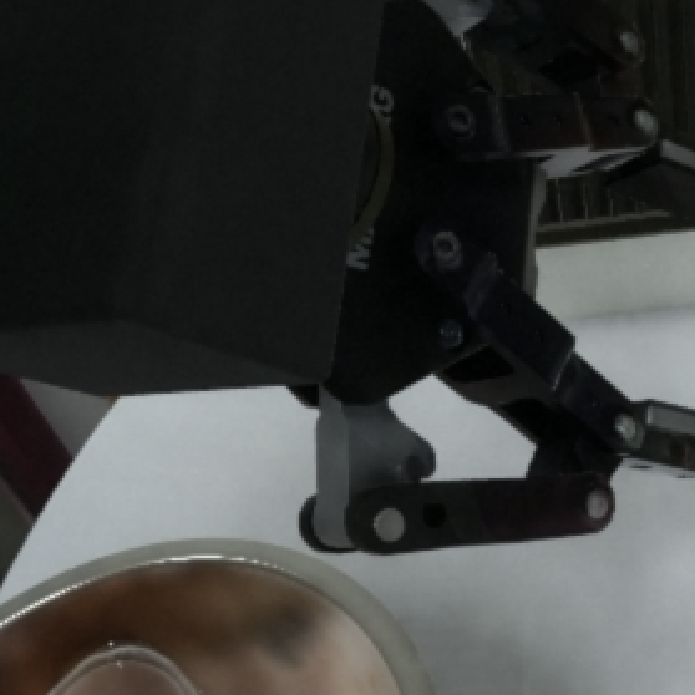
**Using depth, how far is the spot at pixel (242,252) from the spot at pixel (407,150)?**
11.8 cm.

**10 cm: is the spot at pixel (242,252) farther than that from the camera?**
No.

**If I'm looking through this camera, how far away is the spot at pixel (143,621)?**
36.3 cm.

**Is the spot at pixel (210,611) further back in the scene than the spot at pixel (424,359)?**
Yes.

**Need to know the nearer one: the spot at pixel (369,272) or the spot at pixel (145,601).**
The spot at pixel (369,272).

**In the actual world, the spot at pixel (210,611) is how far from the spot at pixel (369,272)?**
20.5 cm.

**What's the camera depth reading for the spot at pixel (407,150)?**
19.5 cm.

